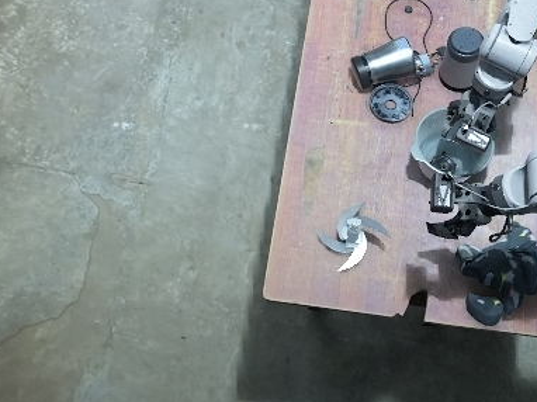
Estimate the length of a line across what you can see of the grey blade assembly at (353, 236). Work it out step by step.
True size ≈ 9.2 cm
Edge pixels: (340, 218), (364, 252)
Size in the image = √((364 − 340)² + (252 − 218)²) = 42 px
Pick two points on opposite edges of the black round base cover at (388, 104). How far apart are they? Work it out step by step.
True size ≈ 10.5 cm
Edge pixels: (369, 104), (413, 104)
Size in the image = 413 − 369 = 44 px
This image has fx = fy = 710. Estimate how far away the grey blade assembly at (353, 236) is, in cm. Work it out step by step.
Depth = focal length × true size ÷ size in the image = 710 × 9.2 ÷ 42 = 155.5 cm
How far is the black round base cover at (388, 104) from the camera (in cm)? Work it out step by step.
Depth = focal length × true size ÷ size in the image = 710 × 10.5 ÷ 44 = 169.4 cm
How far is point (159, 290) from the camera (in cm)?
220.8
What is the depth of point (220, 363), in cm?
213.0
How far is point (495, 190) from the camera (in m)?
1.224
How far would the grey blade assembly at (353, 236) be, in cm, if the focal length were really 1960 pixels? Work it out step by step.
Depth = focal length × true size ÷ size in the image = 1960 × 9.2 ÷ 42 = 429.3 cm
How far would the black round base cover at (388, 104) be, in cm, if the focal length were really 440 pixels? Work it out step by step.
Depth = focal length × true size ÷ size in the image = 440 × 10.5 ÷ 44 = 105.0 cm
